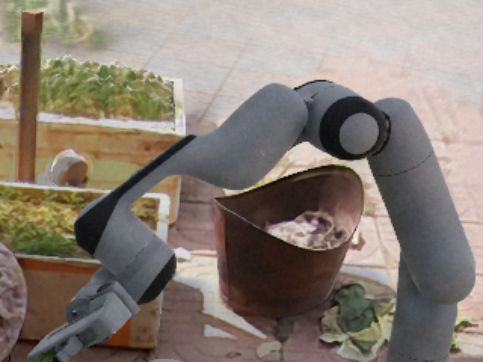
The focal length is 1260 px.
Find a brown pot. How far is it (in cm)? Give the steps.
Pixel: (316, 211)
Edges: (215, 247), (352, 236)
Size in pixels = sqrt((352 - 215)^2 + (247 - 236)^2) = 137 px
Actual size: about 33.1 cm
Depth = focal length * actual size / size in pixels = 1260 * 33.1 / 137 = 304.4 cm
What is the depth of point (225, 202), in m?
3.060
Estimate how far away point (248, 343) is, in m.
2.933
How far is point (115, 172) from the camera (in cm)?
334.1
